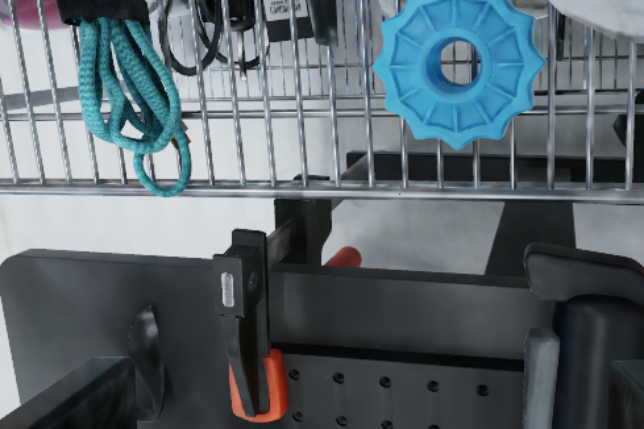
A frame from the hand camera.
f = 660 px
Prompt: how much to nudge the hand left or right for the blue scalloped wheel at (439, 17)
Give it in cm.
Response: 2.0 cm right, approximately.

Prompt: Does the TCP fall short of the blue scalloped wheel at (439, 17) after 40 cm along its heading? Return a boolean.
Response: false

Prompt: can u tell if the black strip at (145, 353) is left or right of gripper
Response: The answer is left.

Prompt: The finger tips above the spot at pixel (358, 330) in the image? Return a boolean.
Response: False.

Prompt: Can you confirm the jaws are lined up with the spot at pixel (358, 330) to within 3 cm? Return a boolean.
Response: false

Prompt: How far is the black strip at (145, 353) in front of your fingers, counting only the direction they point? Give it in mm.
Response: The black strip at (145, 353): 244 mm.

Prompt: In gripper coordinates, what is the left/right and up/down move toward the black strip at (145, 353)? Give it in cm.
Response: Move 14.8 cm left and 7.2 cm down.

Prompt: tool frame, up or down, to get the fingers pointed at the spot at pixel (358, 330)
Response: Move the gripper down.

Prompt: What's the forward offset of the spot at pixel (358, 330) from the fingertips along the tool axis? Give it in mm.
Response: That'd be 217 mm.

